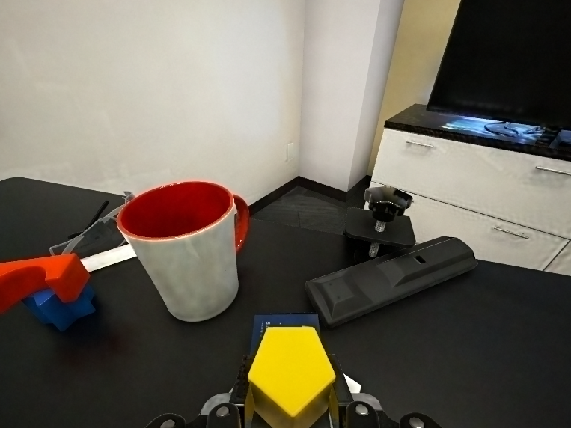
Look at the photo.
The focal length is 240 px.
does the yellow block at (305,372) exceed 0.2 m in distance from the camera
A) Yes
B) No

B

Guess how far the arch block at (17,286) is from the lens.
A) 0.141 m
B) 0.200 m

B

From the viewpoint of this shot, is the black clamp mount at (386,209) under 0.4 m away?
A) No
B) Yes

B

